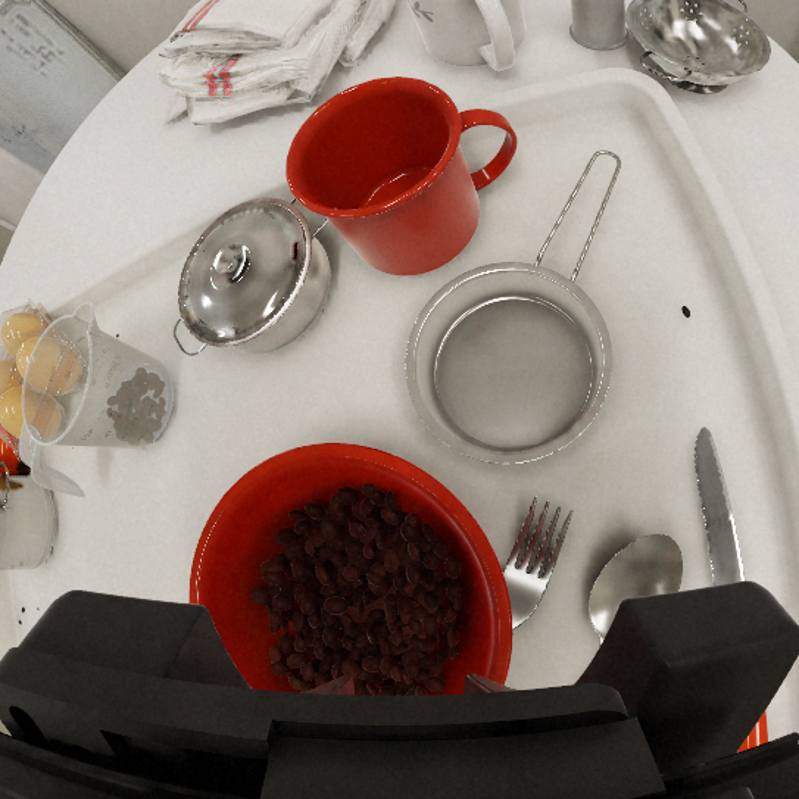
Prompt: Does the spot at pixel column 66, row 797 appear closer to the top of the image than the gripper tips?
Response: No

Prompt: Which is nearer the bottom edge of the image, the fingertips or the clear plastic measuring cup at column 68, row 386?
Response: The fingertips

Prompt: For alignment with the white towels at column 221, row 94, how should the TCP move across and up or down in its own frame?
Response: 15.0 centimetres left, 26.2 centimetres up

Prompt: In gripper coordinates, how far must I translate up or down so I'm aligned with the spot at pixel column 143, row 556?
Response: 7.4 centimetres down

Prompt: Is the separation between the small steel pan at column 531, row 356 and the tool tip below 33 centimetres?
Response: Yes

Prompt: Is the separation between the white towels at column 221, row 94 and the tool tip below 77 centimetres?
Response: Yes

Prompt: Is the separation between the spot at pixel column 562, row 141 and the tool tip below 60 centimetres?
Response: Yes

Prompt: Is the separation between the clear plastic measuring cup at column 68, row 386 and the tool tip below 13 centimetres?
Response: No

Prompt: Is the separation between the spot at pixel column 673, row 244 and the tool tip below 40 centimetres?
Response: Yes

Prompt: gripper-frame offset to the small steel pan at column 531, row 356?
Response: 6.5 centimetres right, 7.0 centimetres up, 14.6 centimetres forward

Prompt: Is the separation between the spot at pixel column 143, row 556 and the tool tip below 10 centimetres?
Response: No

